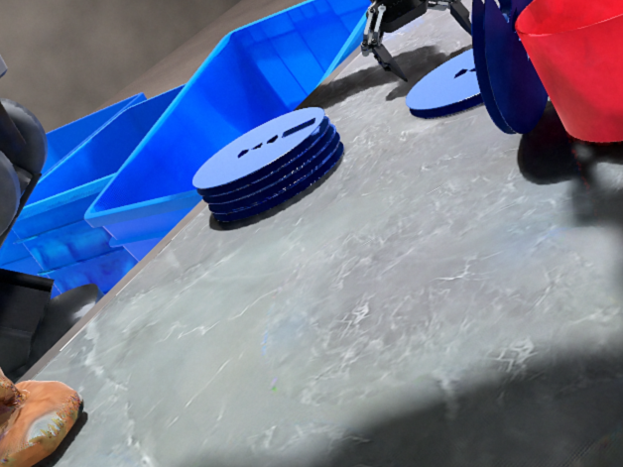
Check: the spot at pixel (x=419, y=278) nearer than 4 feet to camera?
Yes
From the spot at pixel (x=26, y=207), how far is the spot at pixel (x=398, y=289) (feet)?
4.7 feet
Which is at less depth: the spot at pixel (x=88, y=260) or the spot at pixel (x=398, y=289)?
The spot at pixel (x=398, y=289)
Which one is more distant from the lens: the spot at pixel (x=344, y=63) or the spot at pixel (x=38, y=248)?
The spot at pixel (x=38, y=248)
